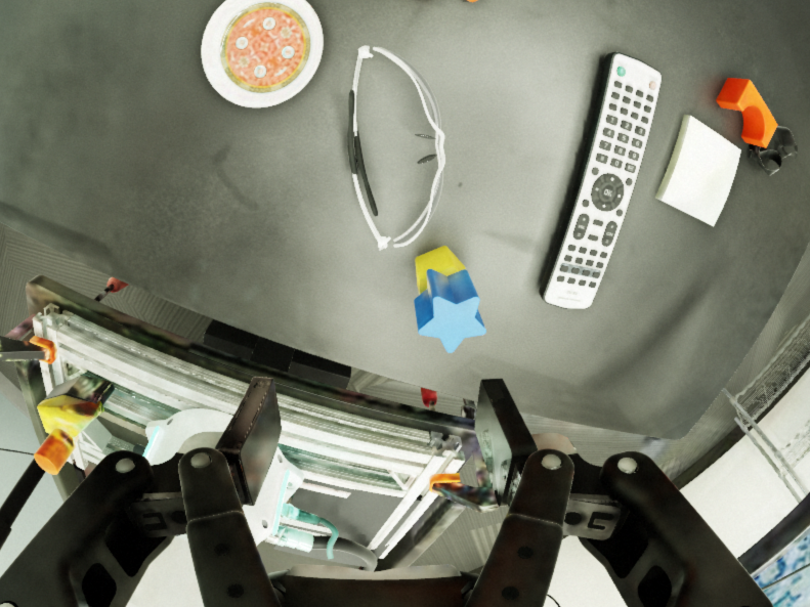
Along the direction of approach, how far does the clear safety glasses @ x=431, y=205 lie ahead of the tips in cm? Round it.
About 14 centimetres
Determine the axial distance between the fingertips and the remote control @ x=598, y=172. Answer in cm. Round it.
About 16 centimetres
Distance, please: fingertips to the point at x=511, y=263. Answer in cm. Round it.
About 22 centimetres
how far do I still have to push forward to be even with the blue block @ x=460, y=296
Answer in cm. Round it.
About 12 centimetres
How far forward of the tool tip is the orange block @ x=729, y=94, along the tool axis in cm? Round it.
About 15 centimetres
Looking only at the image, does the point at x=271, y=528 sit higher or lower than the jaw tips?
Lower
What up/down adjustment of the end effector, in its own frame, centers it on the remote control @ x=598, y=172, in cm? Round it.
7 centimetres up
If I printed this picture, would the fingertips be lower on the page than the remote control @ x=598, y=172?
Yes
